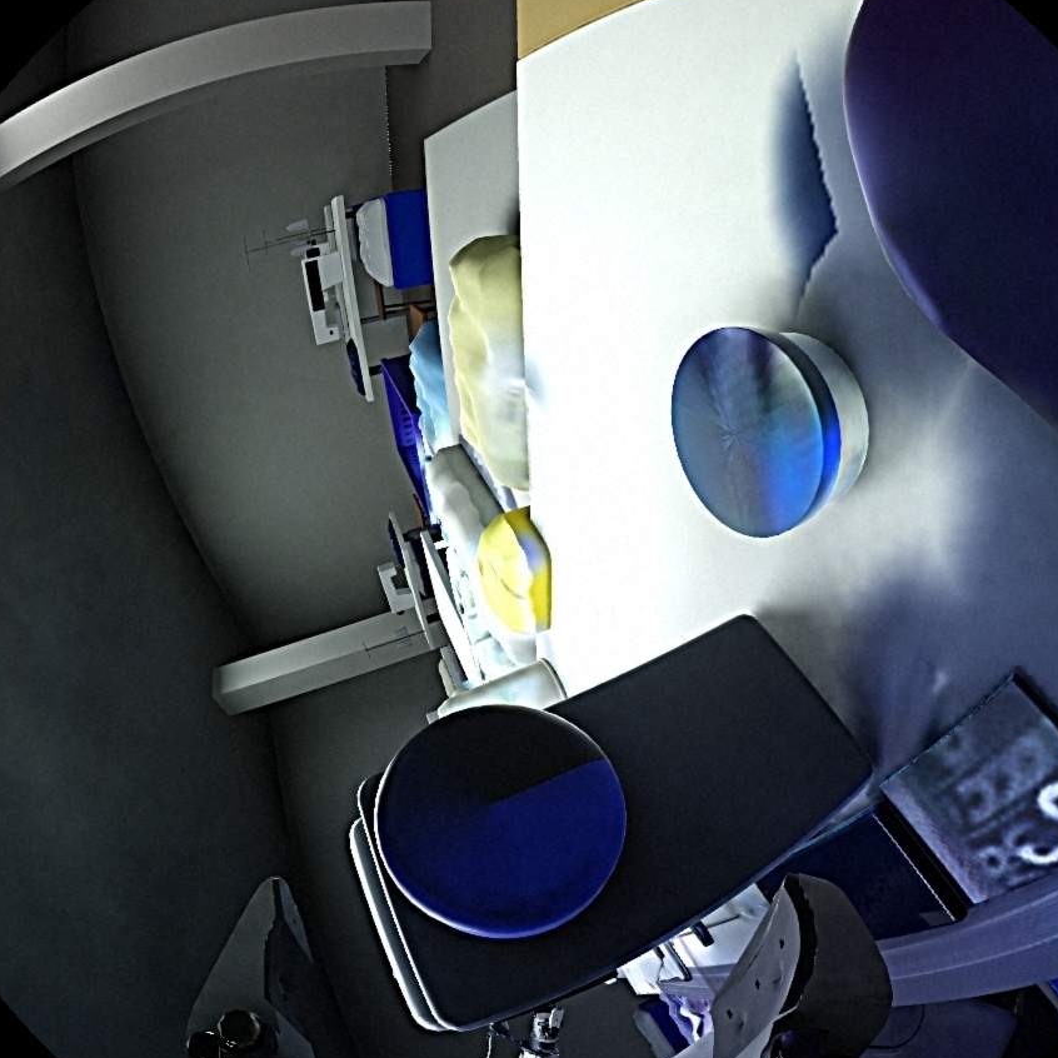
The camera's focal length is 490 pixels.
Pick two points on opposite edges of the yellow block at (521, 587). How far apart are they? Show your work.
Physical size ≈ 14.1 cm
Endpoints: (497, 515), (537, 633)
Apparent size = √((537 - 497)² + (633 - 515)²) = 125 px
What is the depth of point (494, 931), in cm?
9.7
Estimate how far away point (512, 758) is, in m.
0.13
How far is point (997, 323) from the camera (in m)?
0.07
